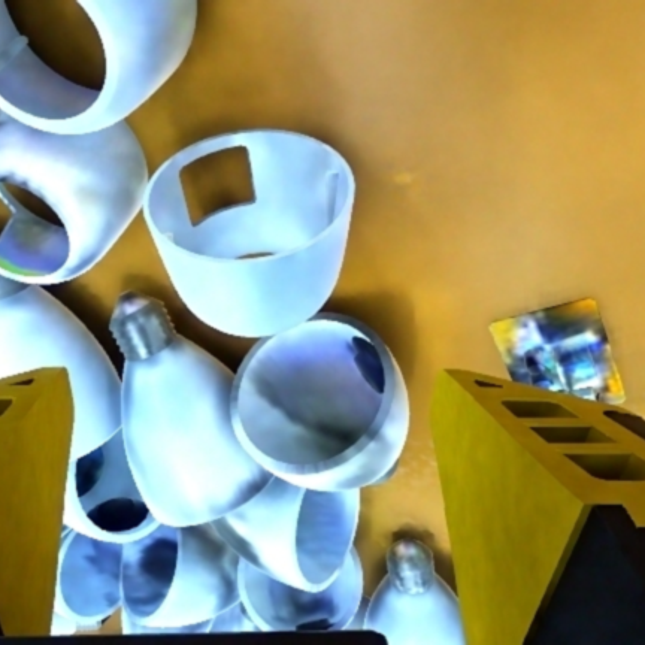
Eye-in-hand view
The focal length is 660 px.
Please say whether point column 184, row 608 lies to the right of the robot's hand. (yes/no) No.
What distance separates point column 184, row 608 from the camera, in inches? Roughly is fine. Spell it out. Fourteen inches.
